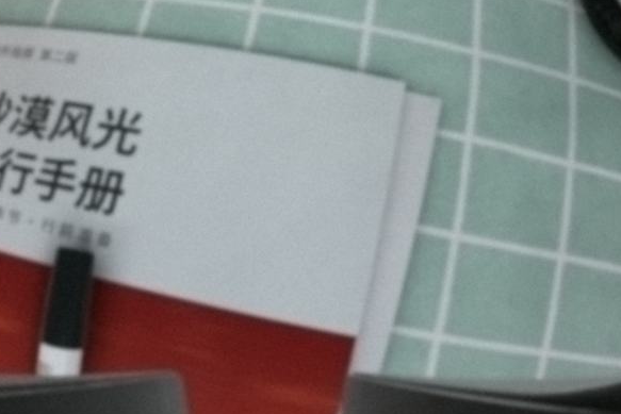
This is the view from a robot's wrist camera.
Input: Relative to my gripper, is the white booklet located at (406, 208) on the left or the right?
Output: right
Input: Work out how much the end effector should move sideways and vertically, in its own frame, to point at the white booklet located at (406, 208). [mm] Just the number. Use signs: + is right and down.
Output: [51, 16]
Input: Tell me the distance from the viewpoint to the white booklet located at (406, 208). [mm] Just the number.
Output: 190
